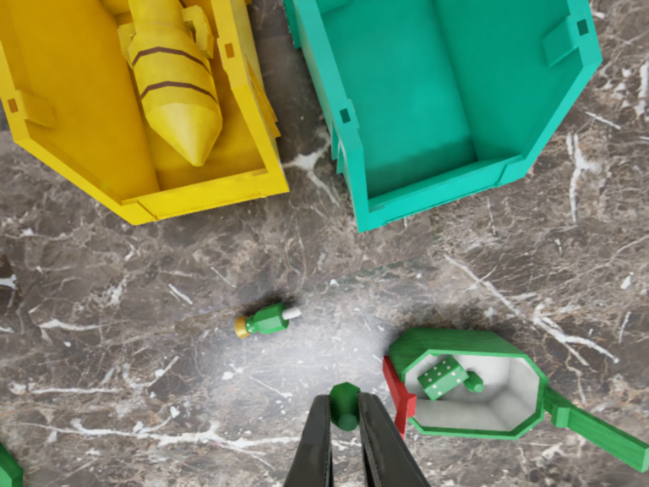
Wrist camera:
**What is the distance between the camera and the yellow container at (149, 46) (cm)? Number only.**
12.9

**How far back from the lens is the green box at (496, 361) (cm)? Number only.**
18.4

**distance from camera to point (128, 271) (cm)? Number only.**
19.2

